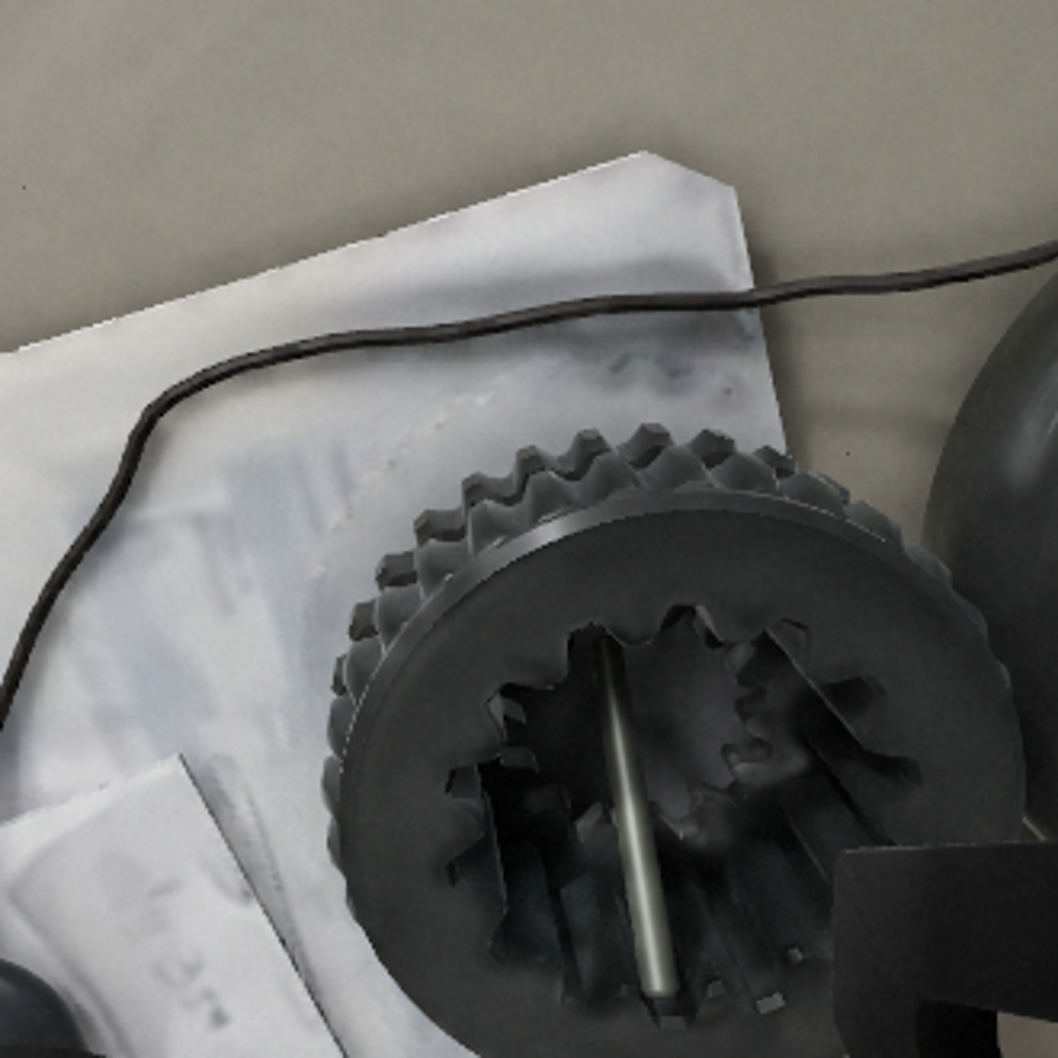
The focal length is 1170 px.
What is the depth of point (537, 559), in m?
0.151
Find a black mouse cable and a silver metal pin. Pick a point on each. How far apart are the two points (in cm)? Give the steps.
Black mouse cable: pixel (825, 286), depth ≈ 17.0 cm
Silver metal pin: pixel (607, 700), depth ≈ 17.9 cm
Gap in the image plane ≈ 6.8 cm
Depth gap = 17.9 - 17.0 = 0.9 cm
Distance = sqrt(gap in the image plane^2 + depth gap^2) = sqrt(6.8^2 + 0.9^2) = 6.9 cm
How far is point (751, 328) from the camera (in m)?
0.179
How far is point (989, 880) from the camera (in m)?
0.073
